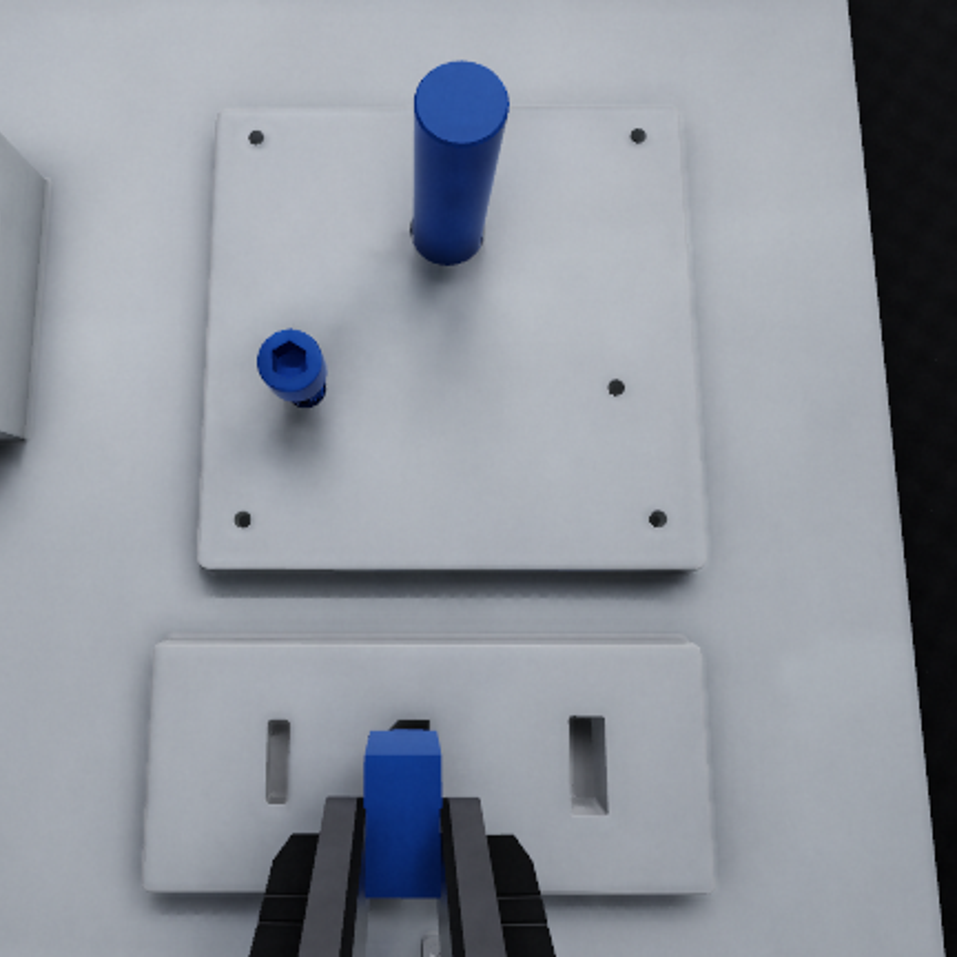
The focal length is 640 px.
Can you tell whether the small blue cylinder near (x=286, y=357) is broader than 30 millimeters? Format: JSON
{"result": false}
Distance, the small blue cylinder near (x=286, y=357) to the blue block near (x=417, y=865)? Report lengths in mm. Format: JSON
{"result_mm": 93}
